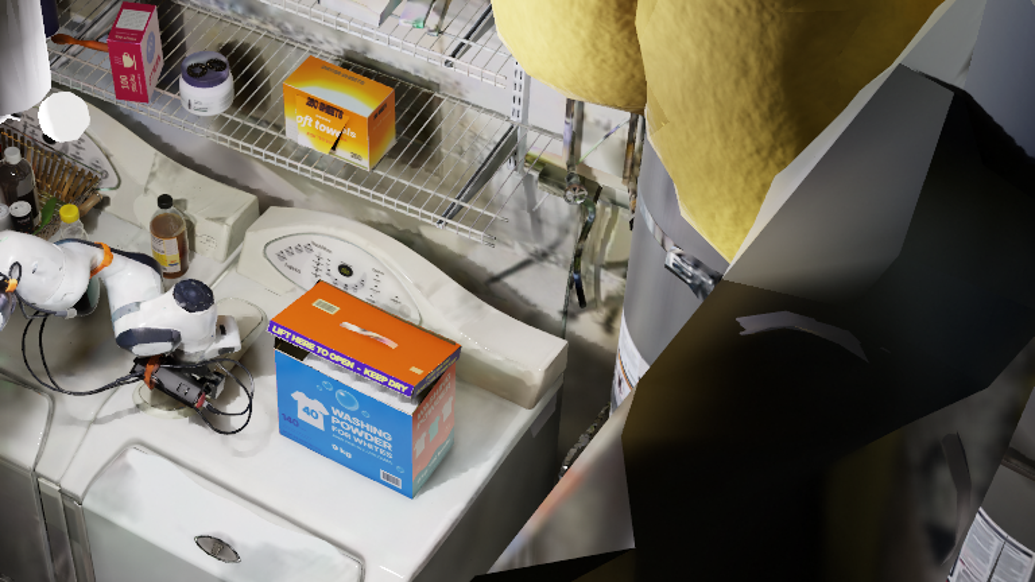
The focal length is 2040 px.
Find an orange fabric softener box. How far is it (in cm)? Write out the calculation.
Pixel: (345, 123)
Edge pixels: (283, 91), (394, 135)
Size in the image = sqrt((394 - 283)^2 + (135 - 91)^2) = 119 px
Physical size: about 22.2 cm
Depth = focal length * physical size / size in the image = 2040 * 22.2 / 119 = 380.6 cm
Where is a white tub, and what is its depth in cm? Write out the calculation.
Pixel: (197, 99)
Edge pixels: (180, 96), (232, 92)
Size in the image = sqrt((232 - 180)^2 + (96 - 92)^2) = 52 px
Physical size: about 9.7 cm
Depth = focal length * physical size / size in the image = 2040 * 9.7 / 52 = 380.5 cm
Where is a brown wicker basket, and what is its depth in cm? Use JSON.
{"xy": [49, 232], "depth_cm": 397.9}
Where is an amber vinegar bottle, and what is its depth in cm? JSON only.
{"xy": [169, 256], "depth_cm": 391.1}
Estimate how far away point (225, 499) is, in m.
3.61
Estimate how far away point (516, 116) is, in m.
3.86
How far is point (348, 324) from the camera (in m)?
3.51
